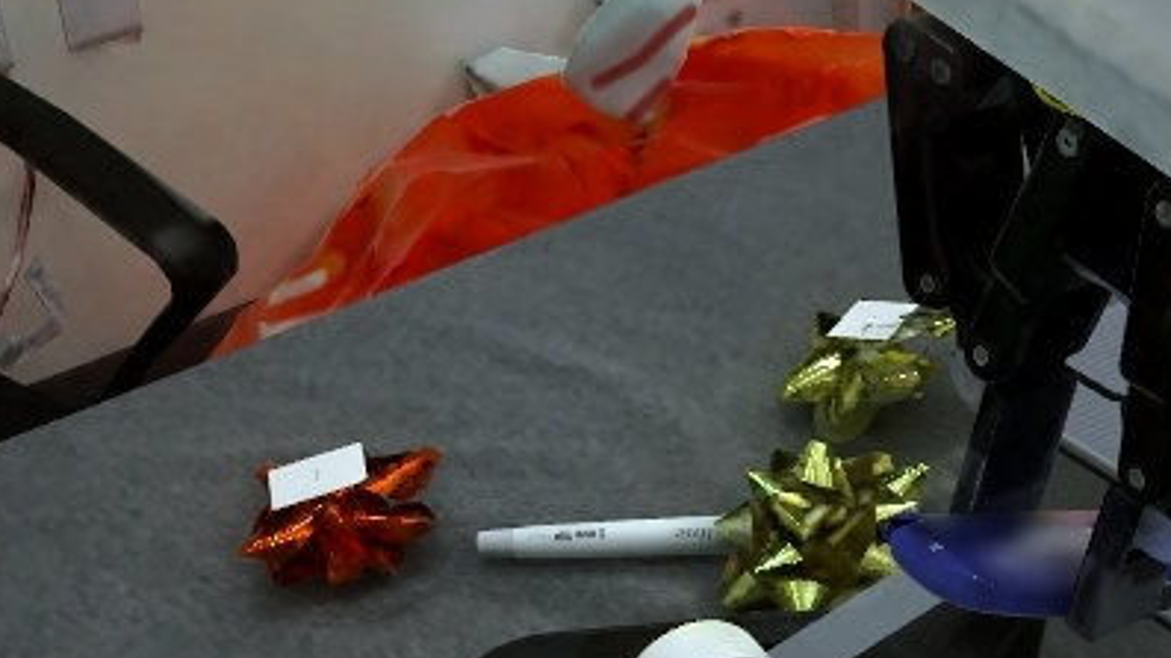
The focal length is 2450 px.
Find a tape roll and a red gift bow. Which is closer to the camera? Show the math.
Tape roll: at (718, 647), depth ≈ 61.2 cm
Red gift bow: at (311, 520), depth ≈ 75.1 cm
Comparison: 61.2 < 75.1
Closer to the camera: tape roll
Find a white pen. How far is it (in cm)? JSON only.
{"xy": [656, 532], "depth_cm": 75.9}
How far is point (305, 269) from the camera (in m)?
2.085
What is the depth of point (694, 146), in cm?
198.1
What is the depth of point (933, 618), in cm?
65.2
